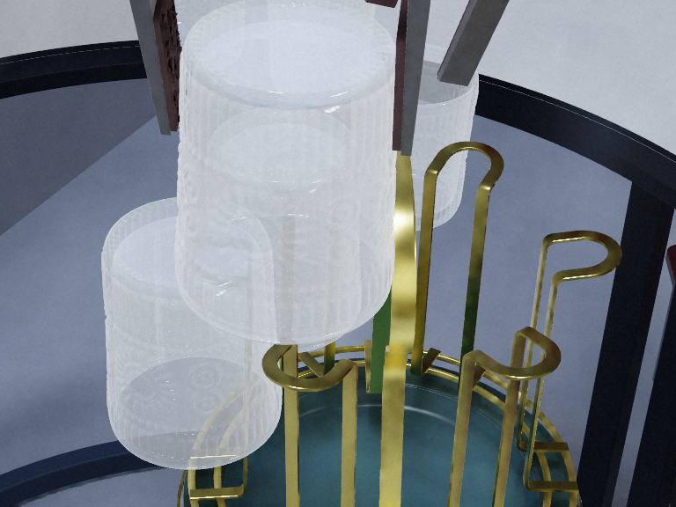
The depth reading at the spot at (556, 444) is 27.9 inches.
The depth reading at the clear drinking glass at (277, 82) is 17.6 inches.
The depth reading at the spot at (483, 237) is 26.5 inches.
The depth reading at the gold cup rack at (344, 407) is 22.8 inches.
